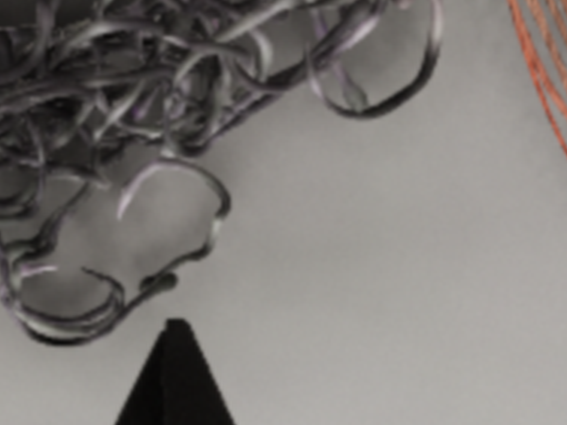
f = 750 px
Tell me which of pixel x=498, y=359 and pixel x=407, y=171 is more distant from the lens.
[a] pixel x=407, y=171
[b] pixel x=498, y=359
b

Pixel x=516, y=359 is how far from the camera?
[a] 0.15 meters
[b] 0.24 meters
a

What's the straight distance from pixel x=523, y=417 over to pixel x=368, y=247?
[a] 0.01 meters
[b] 0.02 meters
[c] 0.06 meters
[d] 0.03 meters
c

Tell me how far into the scene pixel x=316, y=171 sits, measured from the camera.
[a] 0.22 meters
[b] 0.12 meters
[c] 0.67 meters
[d] 0.38 meters
b

